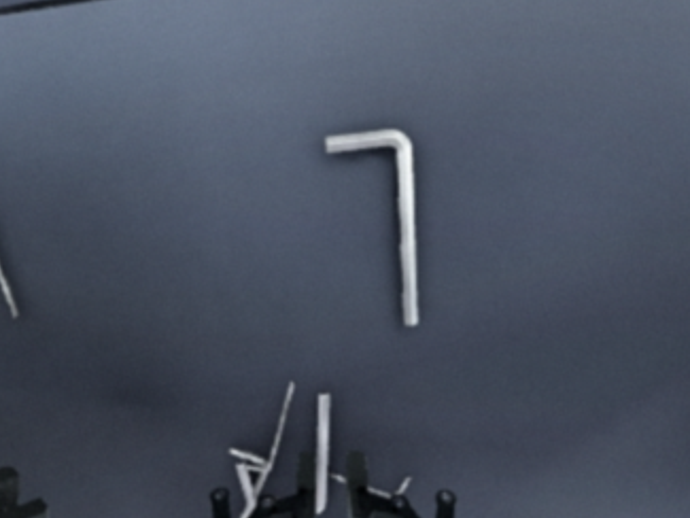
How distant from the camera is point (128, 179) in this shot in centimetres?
16.2

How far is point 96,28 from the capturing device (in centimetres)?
15.1

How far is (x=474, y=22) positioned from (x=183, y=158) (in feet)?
0.38

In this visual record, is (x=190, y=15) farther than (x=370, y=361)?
No

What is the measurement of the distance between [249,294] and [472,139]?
0.11 meters

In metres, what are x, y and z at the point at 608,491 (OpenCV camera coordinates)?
(0.135, 0.126, 0.205)

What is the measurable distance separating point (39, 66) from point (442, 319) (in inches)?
7.36

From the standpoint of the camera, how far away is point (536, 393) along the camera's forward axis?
7.51 inches

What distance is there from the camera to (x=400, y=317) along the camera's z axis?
0.588 feet

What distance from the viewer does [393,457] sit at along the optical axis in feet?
0.64

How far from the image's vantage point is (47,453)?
0.19 m

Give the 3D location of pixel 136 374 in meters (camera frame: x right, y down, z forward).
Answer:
(-0.102, 0.059, 0.180)

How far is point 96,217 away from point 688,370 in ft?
0.89

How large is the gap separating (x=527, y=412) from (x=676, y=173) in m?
0.12

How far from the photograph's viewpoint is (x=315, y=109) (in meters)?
0.16

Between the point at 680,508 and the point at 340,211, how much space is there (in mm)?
238

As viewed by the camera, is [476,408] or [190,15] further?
[476,408]

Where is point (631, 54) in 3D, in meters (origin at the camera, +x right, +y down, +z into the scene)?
(0.099, -0.068, 0.161)

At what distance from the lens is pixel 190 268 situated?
0.17 metres

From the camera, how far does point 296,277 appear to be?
173 mm
